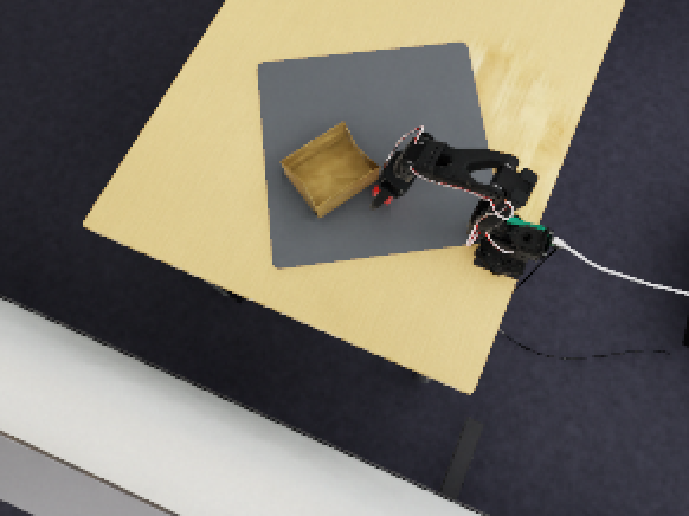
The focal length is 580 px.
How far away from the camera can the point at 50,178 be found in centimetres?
186.6

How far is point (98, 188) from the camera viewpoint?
184.7 centimetres

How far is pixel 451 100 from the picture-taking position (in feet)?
3.365

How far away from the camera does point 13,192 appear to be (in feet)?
6.107

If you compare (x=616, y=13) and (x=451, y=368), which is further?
(x=616, y=13)

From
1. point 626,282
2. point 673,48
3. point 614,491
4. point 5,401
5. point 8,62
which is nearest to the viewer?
point 5,401

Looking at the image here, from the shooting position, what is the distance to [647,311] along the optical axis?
163.2cm

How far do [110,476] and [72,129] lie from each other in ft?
5.412

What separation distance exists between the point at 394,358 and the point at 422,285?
0.418 ft

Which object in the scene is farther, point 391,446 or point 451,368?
point 391,446

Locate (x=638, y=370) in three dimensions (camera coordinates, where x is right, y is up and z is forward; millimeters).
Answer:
(847, -324, 1592)

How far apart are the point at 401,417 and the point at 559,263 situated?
2.137 ft

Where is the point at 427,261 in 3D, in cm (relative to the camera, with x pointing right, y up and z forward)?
(14.2, -0.6, 95.5)

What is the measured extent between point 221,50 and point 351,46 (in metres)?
0.240

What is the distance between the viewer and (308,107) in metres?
1.040

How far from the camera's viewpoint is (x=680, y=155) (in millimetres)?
1747

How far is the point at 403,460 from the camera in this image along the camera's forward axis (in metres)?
1.582
